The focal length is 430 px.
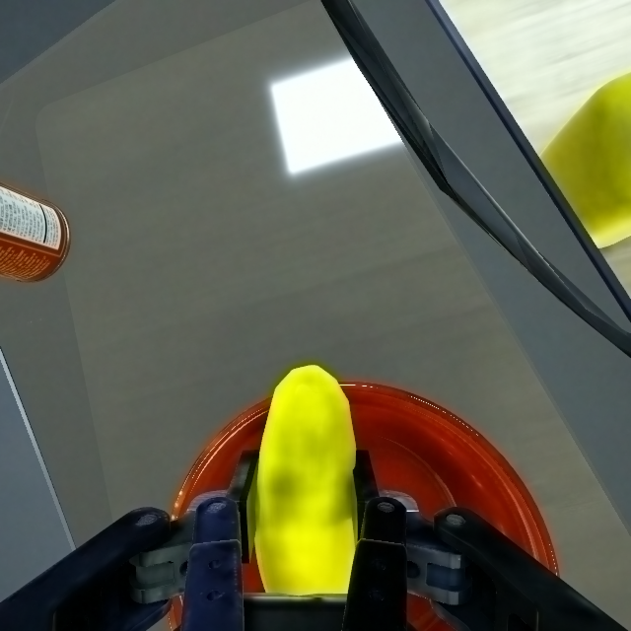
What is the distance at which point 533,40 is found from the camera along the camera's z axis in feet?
0.774

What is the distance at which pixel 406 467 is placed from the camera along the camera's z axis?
22.3 cm

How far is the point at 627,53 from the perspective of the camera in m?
0.227

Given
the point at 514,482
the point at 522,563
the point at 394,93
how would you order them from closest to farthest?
the point at 394,93 < the point at 522,563 < the point at 514,482

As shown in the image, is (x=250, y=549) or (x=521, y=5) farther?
(x=521, y=5)

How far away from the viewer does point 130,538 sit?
0.111 m

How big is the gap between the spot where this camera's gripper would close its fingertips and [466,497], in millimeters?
85

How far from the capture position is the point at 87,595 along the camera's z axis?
9.8 cm

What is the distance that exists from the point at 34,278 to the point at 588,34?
0.344m

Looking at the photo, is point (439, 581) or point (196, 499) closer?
point (439, 581)

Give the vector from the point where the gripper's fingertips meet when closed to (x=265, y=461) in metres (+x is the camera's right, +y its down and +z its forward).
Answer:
(-0.012, -0.015, -0.032)

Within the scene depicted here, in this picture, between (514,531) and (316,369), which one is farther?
(514,531)

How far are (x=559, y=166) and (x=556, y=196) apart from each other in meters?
0.077

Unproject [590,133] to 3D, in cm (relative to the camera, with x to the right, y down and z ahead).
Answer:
(9.5, -6.3, 15.0)

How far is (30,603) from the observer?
9.1cm

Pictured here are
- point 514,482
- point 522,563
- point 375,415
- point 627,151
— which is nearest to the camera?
point 522,563

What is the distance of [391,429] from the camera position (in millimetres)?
215

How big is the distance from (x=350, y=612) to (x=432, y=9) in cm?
15.3

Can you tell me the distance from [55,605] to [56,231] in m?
0.225

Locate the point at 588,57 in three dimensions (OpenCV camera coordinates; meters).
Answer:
(0.144, -0.136, 0.230)

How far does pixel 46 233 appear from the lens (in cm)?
25.2

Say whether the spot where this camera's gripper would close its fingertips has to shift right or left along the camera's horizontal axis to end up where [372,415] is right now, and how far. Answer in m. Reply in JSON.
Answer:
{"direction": "right", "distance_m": 0.031}

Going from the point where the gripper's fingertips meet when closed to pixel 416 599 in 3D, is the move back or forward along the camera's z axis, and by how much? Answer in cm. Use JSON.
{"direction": "forward", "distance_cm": 4.4}

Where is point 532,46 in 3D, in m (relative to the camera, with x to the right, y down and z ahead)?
(0.118, -0.146, 0.236)

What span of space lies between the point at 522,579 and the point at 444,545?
24mm

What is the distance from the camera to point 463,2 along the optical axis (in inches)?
9.62

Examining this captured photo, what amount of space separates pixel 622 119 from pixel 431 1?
71 mm
